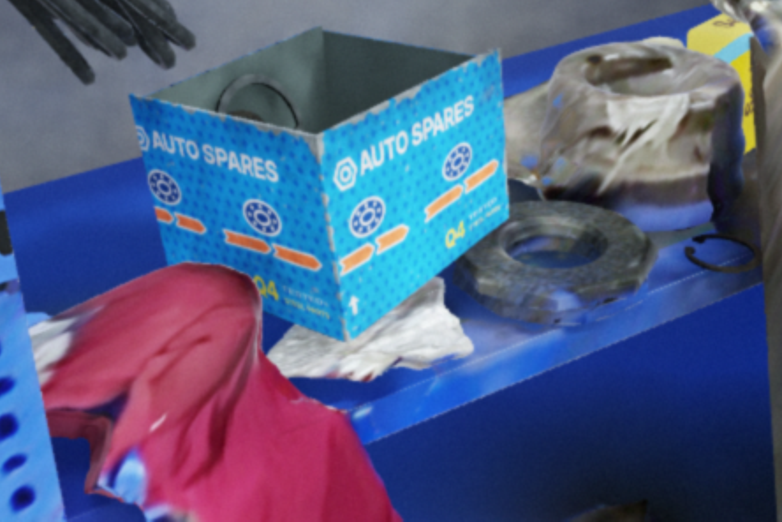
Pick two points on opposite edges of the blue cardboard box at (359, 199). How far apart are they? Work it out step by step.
Real span ≈ 19.7 cm
Opposite edges: (164, 244), (506, 166)
Span in the image = √((506 − 164)² + (244 − 166)²) = 351 px
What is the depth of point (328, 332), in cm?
57.0
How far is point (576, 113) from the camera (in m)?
0.734
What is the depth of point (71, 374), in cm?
52.8
